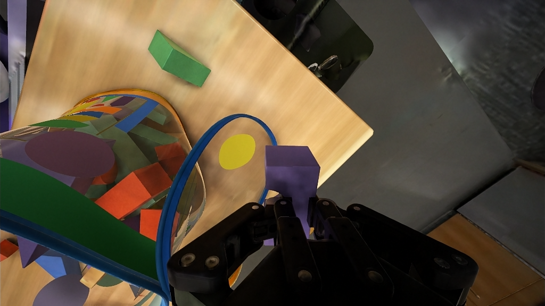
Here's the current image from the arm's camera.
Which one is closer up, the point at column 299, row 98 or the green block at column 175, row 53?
green block at column 175, row 53
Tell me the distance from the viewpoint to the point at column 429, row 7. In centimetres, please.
117.5
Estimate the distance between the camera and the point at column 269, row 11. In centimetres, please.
111.4
